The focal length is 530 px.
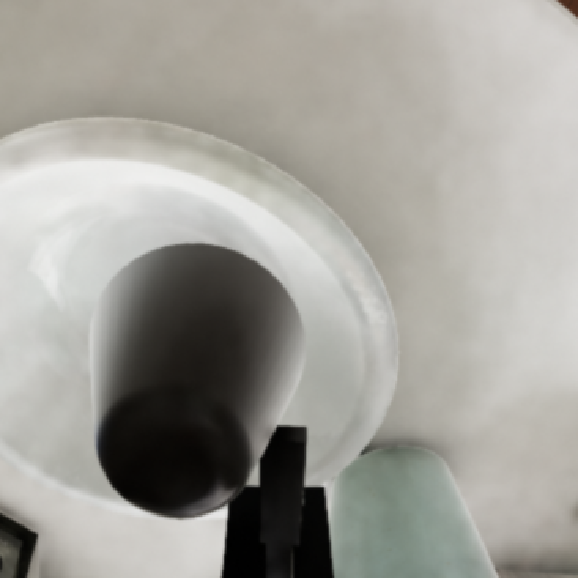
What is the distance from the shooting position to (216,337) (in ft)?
0.212

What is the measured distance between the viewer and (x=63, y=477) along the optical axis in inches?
6.36

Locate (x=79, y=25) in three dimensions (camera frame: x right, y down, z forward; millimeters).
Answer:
(-56, -70, 121)

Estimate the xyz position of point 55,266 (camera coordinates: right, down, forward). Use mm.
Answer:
(-74, -7, 156)

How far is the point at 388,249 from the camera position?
0.161 m

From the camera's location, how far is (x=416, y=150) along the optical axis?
0.143 meters

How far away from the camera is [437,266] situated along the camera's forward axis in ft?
0.541

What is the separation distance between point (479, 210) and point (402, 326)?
4.9 cm

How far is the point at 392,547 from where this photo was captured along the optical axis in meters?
0.165

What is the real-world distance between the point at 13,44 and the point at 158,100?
0.151 feet

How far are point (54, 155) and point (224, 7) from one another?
5.9cm

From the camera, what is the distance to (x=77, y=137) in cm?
9.6

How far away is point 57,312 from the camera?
165 millimetres
